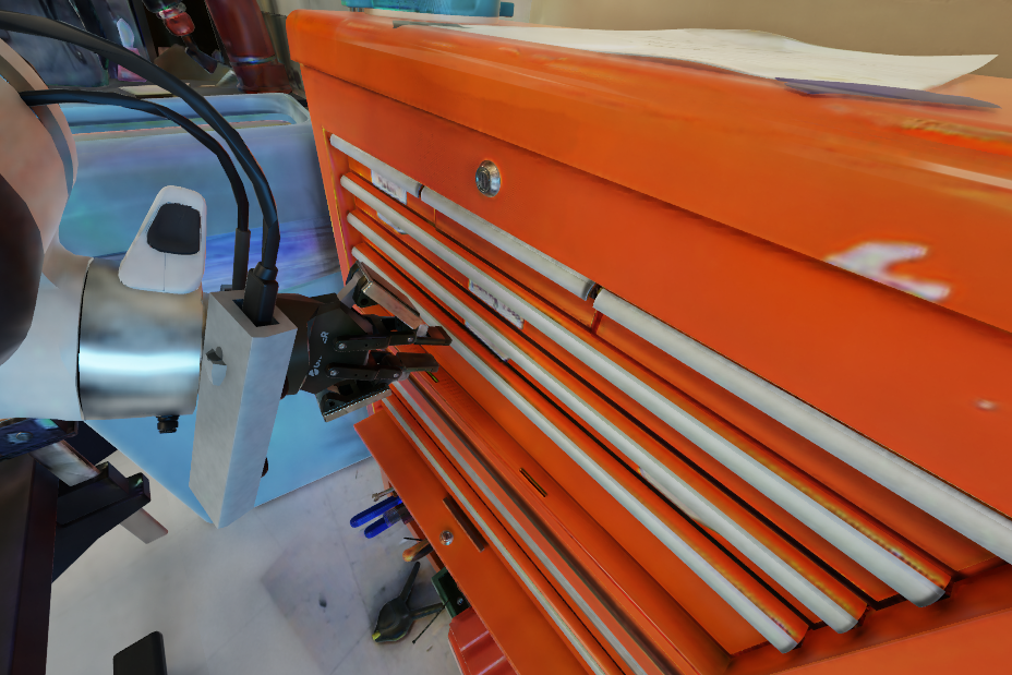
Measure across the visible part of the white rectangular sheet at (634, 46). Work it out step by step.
True size ≈ 29.6 cm
Endpoints: (392, 22), (954, 79)
Size in pixels = √((954 − 392)² + (79 − 22)²) = 565 px
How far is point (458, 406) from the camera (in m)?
0.427
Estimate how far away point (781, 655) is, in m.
0.219
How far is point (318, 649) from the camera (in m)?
0.783
